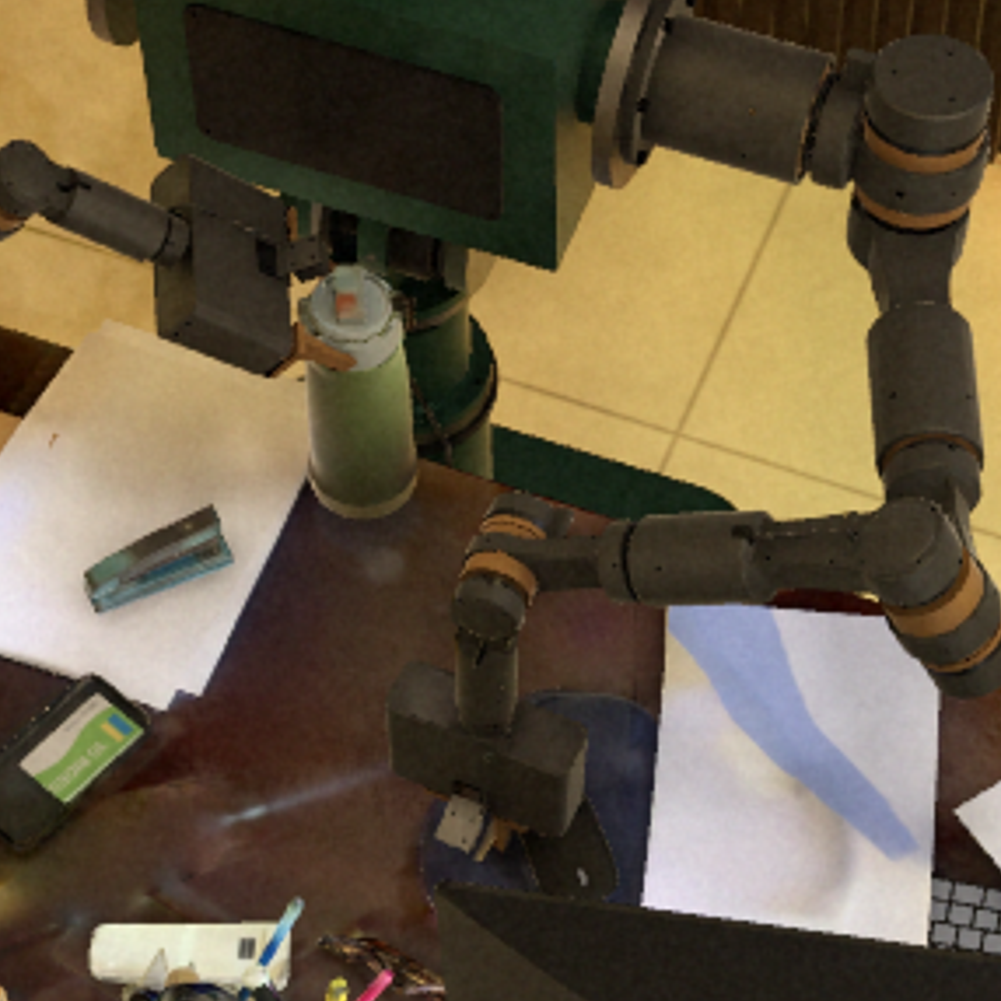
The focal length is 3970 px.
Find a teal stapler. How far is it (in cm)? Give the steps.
Pixel: (201, 540)
Opposite edges: (91, 599), (219, 534)
Size in pixels = √((219 − 91)² + (599 − 534)²) = 144 px
Actual size ≈ 11.0 cm
Distance = focal length × actual size ÷ size in pixels = 3970 × 11.0 ÷ 144 = 303.3 cm
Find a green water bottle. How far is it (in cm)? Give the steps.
Pixel: (351, 404)
Opposite edges: (308, 436), (412, 426)
Size in pixels = √((412 − 308)² + (436 − 426)²) = 104 px
Actual size ≈ 7.9 cm
Distance = focal length × actual size ÷ size in pixels = 3970 × 7.9 ÷ 104 = 301.6 cm
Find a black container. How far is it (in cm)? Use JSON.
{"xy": [29, 810], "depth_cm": 298.2}
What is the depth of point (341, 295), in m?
2.887
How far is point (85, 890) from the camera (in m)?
2.951
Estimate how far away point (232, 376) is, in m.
3.170
